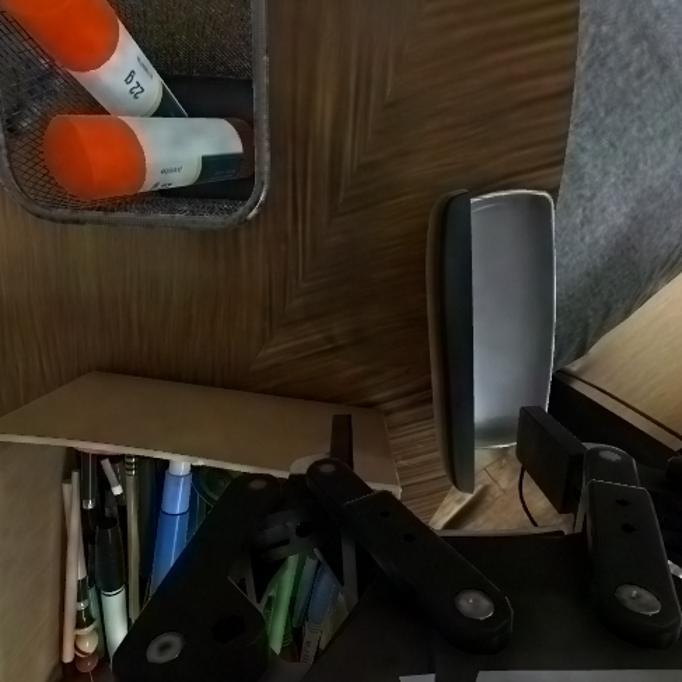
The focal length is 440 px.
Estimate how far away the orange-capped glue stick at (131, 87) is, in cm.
19.2
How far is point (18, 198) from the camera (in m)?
0.16
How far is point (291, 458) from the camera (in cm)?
21.8
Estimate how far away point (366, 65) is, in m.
0.24
